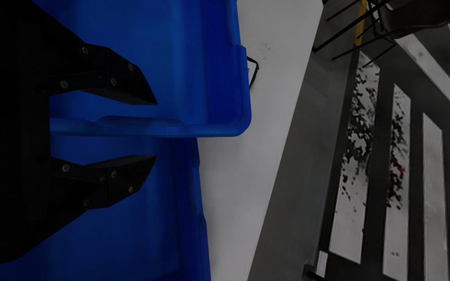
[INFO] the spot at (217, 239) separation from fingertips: 27.8 cm.
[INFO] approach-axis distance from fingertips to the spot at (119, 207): 10.8 cm.
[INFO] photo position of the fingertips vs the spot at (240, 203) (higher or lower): Higher.
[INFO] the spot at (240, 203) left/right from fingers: 9.5 cm right.
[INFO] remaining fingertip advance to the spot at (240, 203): 21.7 cm.
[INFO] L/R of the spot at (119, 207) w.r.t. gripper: Left.
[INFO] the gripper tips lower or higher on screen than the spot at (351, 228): Higher.
